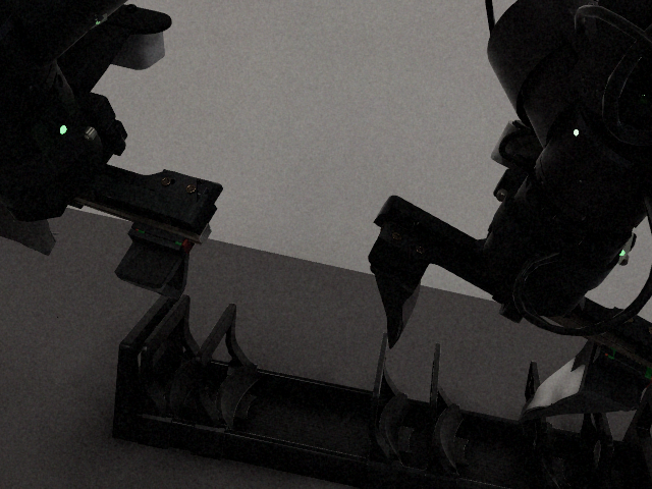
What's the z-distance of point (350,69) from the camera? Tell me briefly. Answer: Maybe 98.4 centimeters.
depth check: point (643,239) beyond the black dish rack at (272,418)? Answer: Yes.
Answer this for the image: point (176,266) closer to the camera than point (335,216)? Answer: Yes.
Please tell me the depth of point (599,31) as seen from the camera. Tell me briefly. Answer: 37.7 centimeters from the camera.
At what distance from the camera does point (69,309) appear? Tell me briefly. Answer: Approximately 86.3 centimeters.
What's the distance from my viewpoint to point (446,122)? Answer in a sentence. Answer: It's roughly 97.8 centimeters from the lens.
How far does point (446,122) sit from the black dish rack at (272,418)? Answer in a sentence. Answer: The distance is about 40.4 centimeters.
